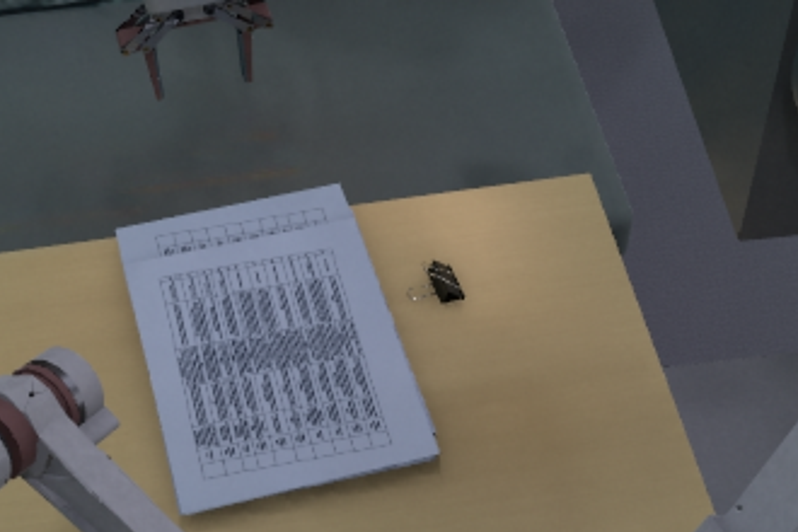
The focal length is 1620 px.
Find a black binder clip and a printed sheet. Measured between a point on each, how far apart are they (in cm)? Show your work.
Black binder clip: at (441, 276), depth ≈ 146.7 cm
Printed sheet: at (252, 359), depth ≈ 140.4 cm
Offset across the image ≈ 18.1 cm
Depth offset = 146.7 - 140.4 = 6.3 cm
Straight-line distance = sqrt(offset across the image^2 + depth offset^2) = sqrt(18.1^2 + 6.3^2) = 19.2 cm
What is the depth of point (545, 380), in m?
1.415
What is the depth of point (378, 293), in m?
1.449
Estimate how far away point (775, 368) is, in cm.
187.2
